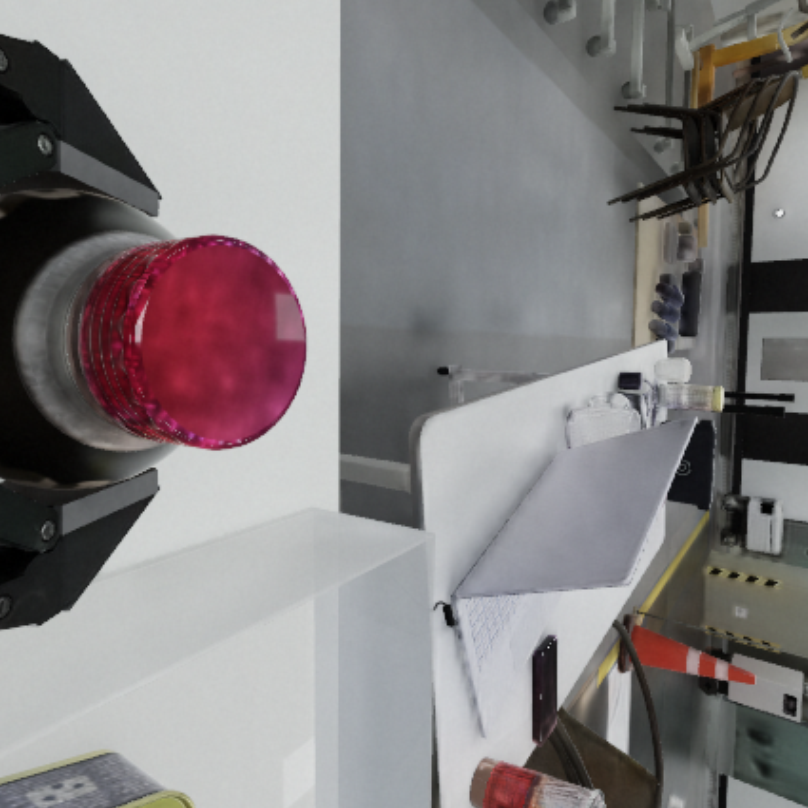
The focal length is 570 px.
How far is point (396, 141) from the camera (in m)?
1.646
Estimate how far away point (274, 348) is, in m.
0.107
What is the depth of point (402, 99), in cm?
165.9
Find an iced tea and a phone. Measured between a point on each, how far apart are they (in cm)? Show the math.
Iced tea: at (493, 795), depth ~ 72.5 cm
Phone: at (548, 670), depth ~ 91.8 cm
Offset across the image ~ 13.1 cm
Depth offset = 91.8 - 72.5 = 19.3 cm
Distance = sqrt(offset across the image**2 + depth offset**2) = sqrt(13.1**2 + 19.3**2) = 23.3 cm
